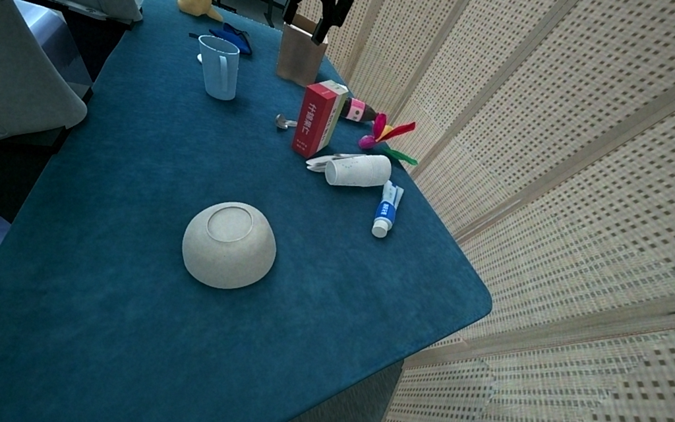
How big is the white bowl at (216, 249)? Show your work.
True span ≈ 11.3 cm
Edges: (229, 202), (229, 288)
Apparent span = 288 − 202 = 86 px
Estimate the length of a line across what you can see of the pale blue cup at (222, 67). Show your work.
True span ≈ 7.3 cm
Edges: (203, 67), (237, 67)
Apparent span = 237 − 203 = 34 px
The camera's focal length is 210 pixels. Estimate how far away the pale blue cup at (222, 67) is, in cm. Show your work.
Distance from the camera = focal length × true span / apparent span = 210 × 7.3 / 34 = 45.1 cm
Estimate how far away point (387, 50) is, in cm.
137.3
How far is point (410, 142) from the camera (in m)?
1.395
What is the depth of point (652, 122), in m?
0.580
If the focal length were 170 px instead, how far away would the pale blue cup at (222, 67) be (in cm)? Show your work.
Distance from the camera = focal length × true span / apparent span = 170 × 7.3 / 34 = 36.5 cm
